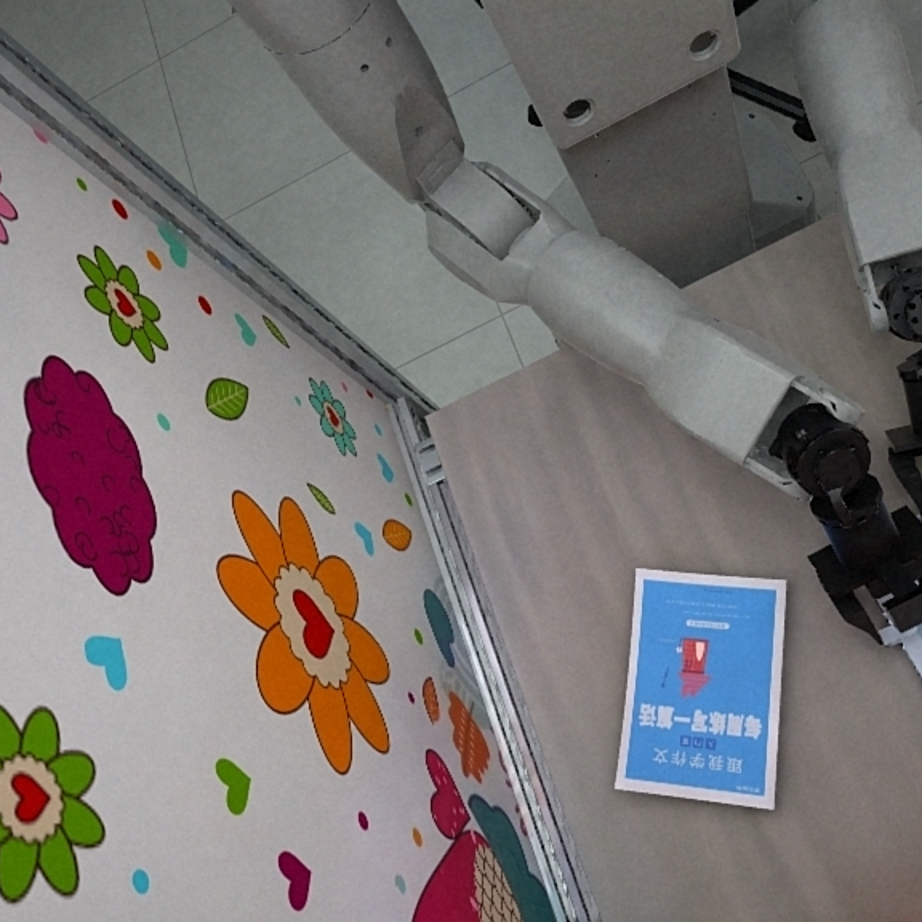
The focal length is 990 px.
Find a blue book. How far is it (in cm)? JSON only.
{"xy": [701, 711], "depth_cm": 99.9}
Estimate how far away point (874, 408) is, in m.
1.06
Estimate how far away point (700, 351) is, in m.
0.85
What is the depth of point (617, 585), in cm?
108.2
